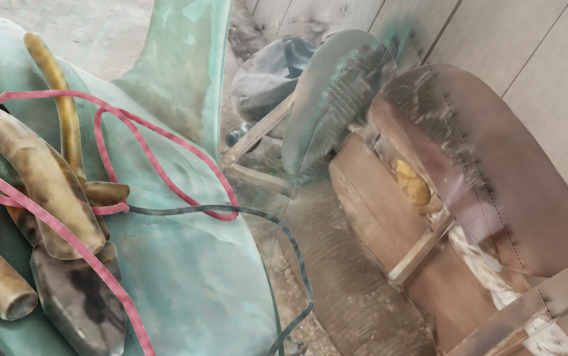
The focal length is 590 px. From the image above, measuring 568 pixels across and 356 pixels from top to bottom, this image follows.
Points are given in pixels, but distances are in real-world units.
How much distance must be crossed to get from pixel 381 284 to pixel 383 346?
0.359 ft

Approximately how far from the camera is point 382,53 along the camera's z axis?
1017mm

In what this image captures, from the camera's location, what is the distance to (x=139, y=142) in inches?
11.89

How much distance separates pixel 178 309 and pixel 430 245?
66.9 centimetres

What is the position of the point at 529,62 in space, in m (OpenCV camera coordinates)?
(0.365, -0.172, 0.878)

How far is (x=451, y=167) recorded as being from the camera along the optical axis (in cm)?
82.5

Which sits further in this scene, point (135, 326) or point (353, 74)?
point (353, 74)

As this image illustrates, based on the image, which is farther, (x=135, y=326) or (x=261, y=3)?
(x=261, y=3)

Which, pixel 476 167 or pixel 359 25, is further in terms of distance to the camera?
pixel 359 25

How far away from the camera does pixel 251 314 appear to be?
0.255 m

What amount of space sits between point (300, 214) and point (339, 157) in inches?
4.75

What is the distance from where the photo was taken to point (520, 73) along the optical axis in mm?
890

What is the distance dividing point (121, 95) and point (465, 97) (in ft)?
1.991

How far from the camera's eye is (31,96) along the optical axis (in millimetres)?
280

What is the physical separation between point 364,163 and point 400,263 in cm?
18.5

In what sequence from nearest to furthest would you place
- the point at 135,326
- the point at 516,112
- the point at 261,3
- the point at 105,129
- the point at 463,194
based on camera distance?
1. the point at 135,326
2. the point at 105,129
3. the point at 463,194
4. the point at 516,112
5. the point at 261,3

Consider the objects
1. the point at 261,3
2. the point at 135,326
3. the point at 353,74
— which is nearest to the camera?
the point at 135,326

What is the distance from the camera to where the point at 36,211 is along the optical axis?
0.701 feet

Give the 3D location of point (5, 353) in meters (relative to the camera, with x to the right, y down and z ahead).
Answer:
(-0.093, 0.059, 0.197)

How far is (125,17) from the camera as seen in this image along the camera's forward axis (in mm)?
1462

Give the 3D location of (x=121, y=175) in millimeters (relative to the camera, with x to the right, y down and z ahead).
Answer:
(-81, -1, 291)

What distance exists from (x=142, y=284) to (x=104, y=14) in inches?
52.04

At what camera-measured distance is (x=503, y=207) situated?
2.522ft
